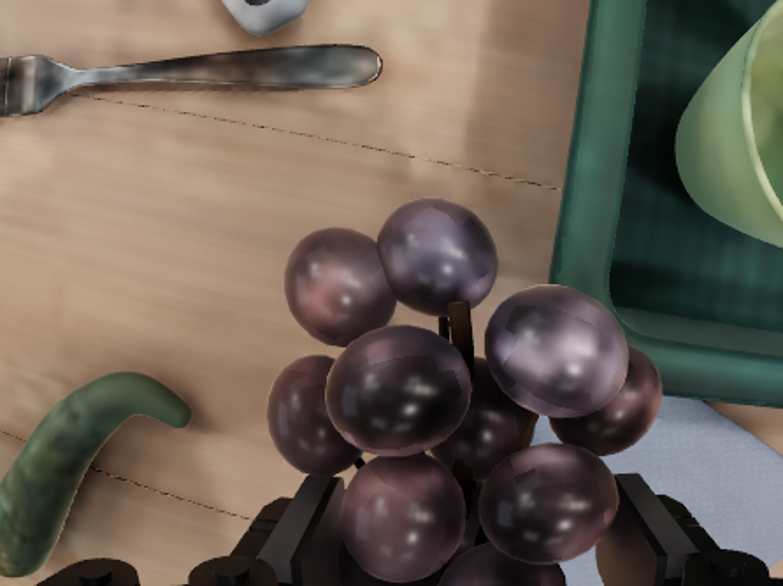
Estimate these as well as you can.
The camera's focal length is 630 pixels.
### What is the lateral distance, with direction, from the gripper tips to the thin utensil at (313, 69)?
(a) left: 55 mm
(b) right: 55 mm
a

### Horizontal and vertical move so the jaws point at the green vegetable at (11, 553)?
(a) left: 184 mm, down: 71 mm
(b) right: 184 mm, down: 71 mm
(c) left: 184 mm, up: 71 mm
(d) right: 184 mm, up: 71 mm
a

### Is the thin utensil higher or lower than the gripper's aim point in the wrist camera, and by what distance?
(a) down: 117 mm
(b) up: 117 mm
b

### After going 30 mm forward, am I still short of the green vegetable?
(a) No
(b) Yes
b

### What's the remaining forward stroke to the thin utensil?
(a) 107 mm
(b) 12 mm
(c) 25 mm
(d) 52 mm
a

